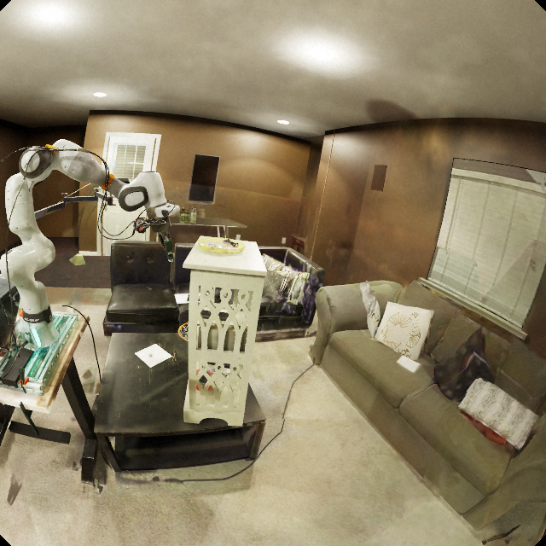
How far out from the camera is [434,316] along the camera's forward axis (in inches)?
71.58

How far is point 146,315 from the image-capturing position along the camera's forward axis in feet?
6.08

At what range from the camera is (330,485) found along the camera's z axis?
1.07m

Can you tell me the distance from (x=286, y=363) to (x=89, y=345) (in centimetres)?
172.0

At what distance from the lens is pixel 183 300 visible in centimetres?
211.0

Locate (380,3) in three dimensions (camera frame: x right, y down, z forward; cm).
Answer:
(53.3, -133.0, 70.6)

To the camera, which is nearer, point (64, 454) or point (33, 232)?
point (33, 232)

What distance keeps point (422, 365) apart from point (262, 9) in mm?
2606

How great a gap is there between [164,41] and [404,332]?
2928mm

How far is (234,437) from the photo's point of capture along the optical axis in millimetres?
1309

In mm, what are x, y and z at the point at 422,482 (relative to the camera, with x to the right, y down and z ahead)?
(911, 1275, 1033)

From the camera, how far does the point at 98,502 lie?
689mm

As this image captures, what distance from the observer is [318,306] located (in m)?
2.16

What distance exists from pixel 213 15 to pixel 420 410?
2.71 meters

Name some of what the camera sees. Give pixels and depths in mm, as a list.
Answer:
- white paper napkin (155, 357): 1346 mm
- yellow plate (228, 250): 899 mm
- white shelf stand (244, 277): 810 mm

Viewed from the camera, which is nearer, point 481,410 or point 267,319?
point 481,410

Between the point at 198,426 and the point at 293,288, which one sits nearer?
the point at 198,426

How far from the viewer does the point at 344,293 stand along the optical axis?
2.10 meters
